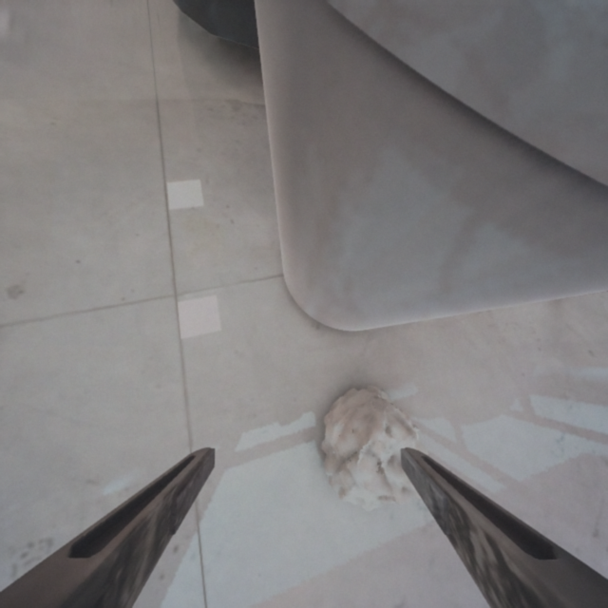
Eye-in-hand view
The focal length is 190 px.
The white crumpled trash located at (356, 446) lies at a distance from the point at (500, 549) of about 0.11 m.
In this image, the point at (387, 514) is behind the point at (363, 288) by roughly 0.10 m.
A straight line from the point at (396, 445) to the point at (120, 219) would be 0.41 m long.
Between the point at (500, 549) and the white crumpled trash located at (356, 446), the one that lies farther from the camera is the white crumpled trash located at (356, 446).
